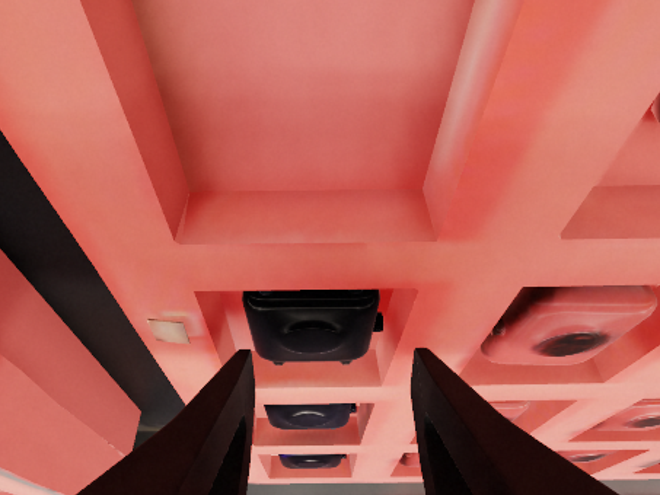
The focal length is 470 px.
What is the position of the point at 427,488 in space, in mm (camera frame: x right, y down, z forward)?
(20, 50, 98)

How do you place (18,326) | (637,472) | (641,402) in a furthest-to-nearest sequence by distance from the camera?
(637,472) > (641,402) > (18,326)

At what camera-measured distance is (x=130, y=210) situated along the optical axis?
0.248 ft

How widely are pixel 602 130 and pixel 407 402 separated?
12.0 centimetres

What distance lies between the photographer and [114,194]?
0.238ft

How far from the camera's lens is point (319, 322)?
0.117 meters

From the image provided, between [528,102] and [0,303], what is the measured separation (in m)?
0.136

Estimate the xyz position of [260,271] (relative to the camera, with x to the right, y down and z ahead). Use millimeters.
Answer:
(-14, 5, 92)

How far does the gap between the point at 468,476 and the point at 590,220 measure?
5.2cm

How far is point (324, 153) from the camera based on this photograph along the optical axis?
84 millimetres

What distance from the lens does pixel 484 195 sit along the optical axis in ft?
0.251

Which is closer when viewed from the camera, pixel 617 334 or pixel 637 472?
pixel 617 334

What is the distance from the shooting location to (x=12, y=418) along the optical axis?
128 millimetres

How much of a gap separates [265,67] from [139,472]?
6.0 cm

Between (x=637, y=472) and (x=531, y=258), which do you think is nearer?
(x=531, y=258)

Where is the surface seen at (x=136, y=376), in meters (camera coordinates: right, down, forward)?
(-0.086, 0.057, 0.203)

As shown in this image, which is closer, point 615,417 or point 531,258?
point 531,258

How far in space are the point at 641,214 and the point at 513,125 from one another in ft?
0.142

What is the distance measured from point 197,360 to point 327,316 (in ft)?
0.133

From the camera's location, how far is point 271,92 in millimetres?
73

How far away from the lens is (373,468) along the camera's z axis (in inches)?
9.94

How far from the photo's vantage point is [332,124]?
0.079 m

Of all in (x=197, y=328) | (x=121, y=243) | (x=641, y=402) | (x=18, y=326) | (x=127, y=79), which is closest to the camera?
(x=127, y=79)
